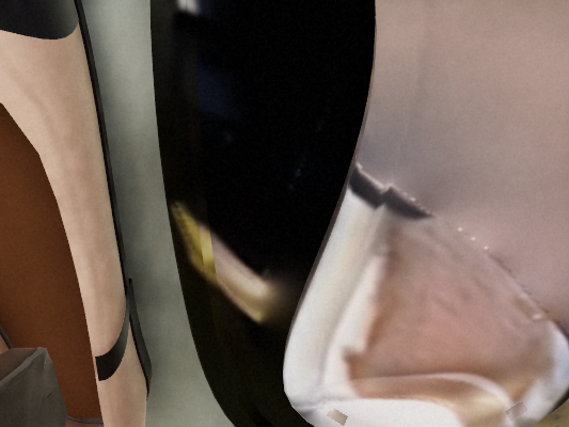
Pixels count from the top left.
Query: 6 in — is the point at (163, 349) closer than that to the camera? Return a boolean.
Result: false
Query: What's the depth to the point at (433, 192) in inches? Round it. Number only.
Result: 7
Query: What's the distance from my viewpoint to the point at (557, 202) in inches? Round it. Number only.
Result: 7
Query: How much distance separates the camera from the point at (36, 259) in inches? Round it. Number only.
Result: 9
